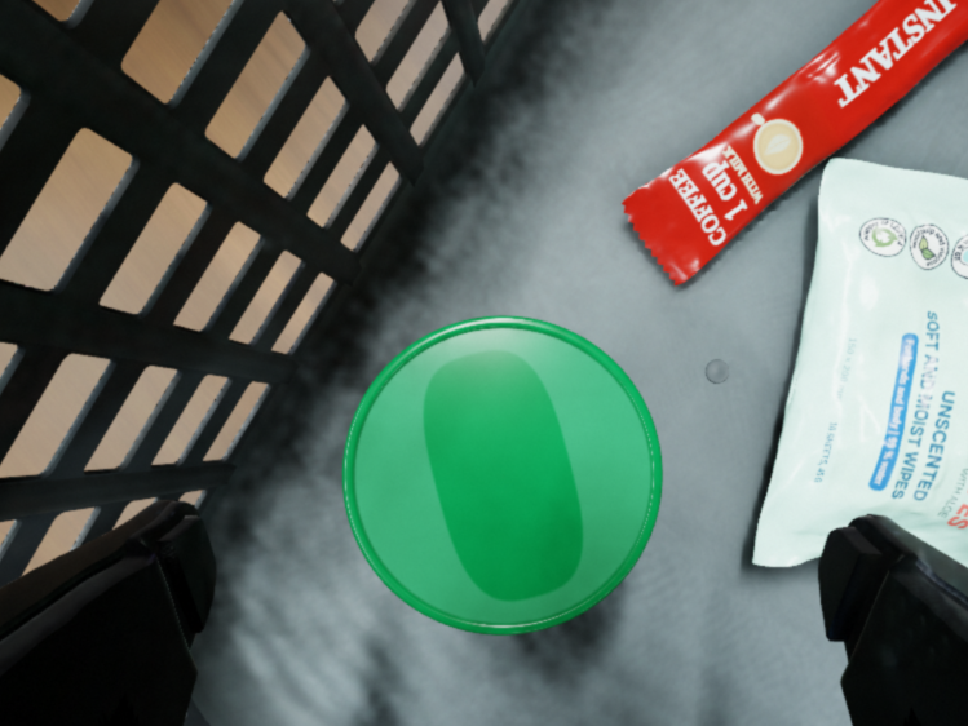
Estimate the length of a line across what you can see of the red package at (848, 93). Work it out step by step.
True span ≈ 2.7 cm
Endpoints: (816, 54), (872, 122)
Apparent span = sqrt((872 - 816)^2 + (122 - 54)^2) = 88 px
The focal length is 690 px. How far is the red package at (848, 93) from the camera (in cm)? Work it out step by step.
Distance from the camera = focal length * true span / apparent span = 690 * 2.7 / 88 = 21.2 cm
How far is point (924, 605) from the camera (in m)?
0.08
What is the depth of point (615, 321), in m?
0.23
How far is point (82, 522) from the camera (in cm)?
25.0
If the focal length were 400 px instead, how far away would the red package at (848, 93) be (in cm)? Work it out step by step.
Distance from the camera = focal length * true span / apparent span = 400 * 2.7 / 88 = 12.3 cm
